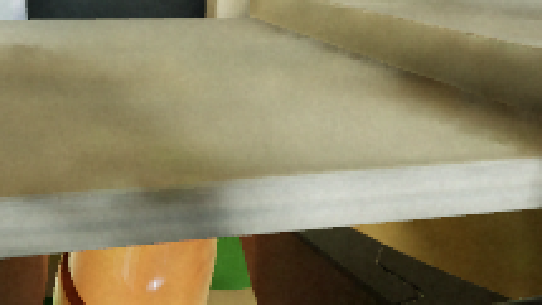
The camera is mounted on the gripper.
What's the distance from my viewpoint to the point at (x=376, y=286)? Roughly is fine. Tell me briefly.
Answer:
Approximately 0.07 meters.
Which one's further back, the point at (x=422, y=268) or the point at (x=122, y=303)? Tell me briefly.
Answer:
The point at (x=122, y=303), I'd say.
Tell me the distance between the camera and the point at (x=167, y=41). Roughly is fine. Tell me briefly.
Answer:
Roughly 0.10 meters.
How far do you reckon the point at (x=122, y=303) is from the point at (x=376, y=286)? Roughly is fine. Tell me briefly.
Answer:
~0.06 meters
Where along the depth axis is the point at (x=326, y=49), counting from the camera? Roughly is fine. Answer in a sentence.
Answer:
It's about 0.11 meters away.
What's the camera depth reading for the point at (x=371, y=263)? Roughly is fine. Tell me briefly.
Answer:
Maybe 0.08 meters.
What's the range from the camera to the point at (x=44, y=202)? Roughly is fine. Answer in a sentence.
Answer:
It's about 0.04 meters away.
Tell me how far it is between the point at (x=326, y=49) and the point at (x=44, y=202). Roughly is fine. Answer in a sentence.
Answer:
My estimate is 0.08 meters.
